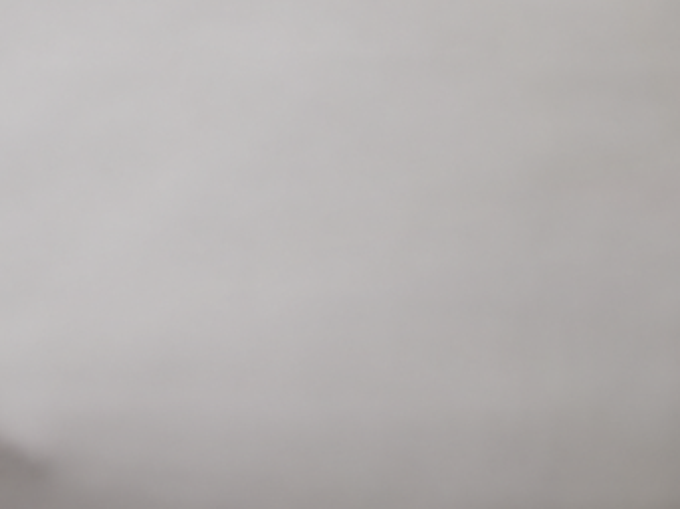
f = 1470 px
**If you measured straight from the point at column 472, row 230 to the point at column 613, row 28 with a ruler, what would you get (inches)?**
~0.5 inches

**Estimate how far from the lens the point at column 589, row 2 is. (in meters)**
Its depth is about 0.080 meters.

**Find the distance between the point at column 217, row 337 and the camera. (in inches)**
Looks like 3.0 inches.

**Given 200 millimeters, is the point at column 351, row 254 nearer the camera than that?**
yes

